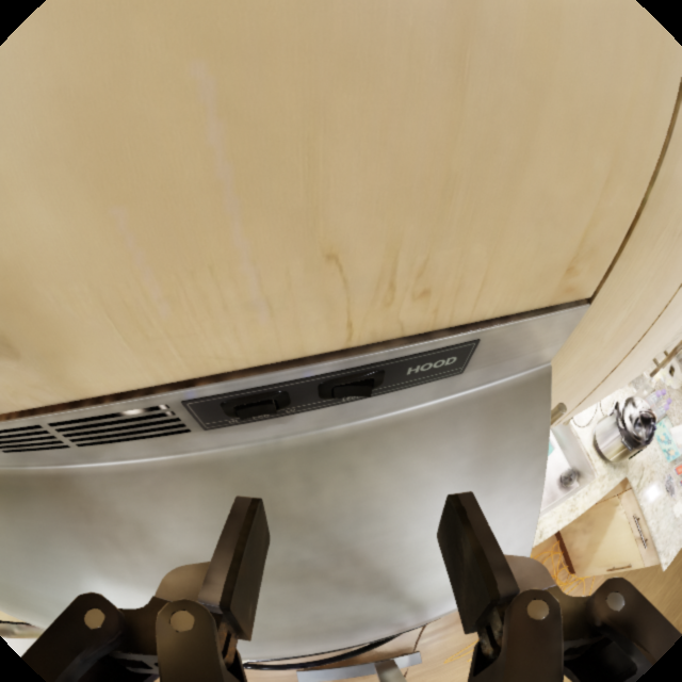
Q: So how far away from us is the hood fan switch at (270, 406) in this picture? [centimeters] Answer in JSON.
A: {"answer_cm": 13.3}
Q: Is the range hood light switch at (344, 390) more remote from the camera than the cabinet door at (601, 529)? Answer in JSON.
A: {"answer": false}
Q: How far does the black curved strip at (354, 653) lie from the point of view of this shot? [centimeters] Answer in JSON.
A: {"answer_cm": 60.2}
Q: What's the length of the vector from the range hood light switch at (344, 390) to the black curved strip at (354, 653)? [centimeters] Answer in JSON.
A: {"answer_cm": 103.9}
